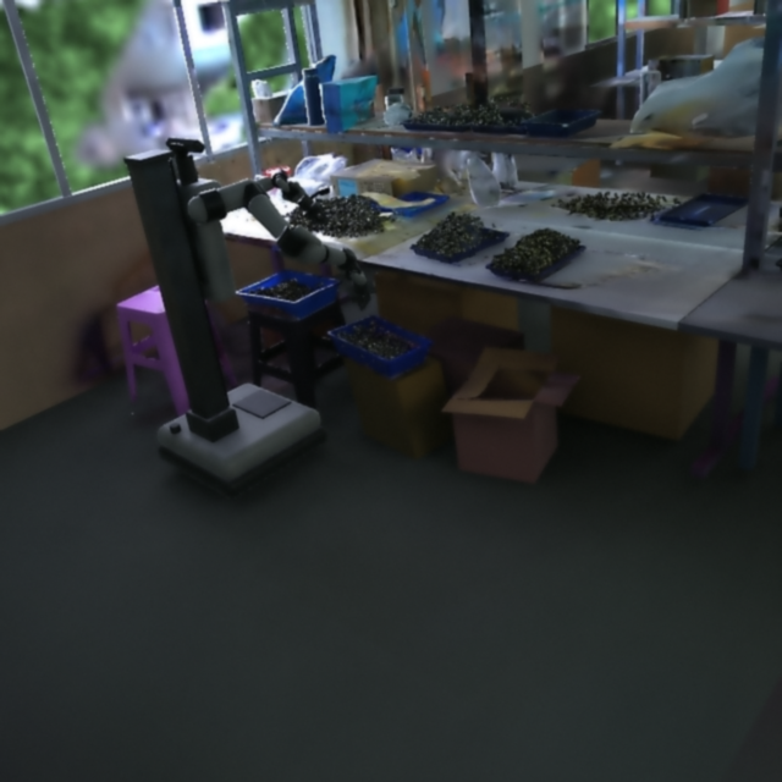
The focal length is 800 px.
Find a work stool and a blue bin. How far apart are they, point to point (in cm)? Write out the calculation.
Work stool: at (303, 341), depth ≈ 322.8 cm
Blue bin: at (397, 364), depth ≈ 289.0 cm
Offset in the image plane ≈ 38.9 cm
Depth offset = 322.8 - 289.0 = 33.8 cm
Distance = √(offset in the image plane² + depth offset²) = √(38.9² + 33.8²) = 51.5 cm
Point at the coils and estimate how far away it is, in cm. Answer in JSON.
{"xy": [528, 257], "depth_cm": 269.7}
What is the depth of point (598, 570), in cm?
244.0
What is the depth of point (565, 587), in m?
2.39
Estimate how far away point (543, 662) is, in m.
2.15
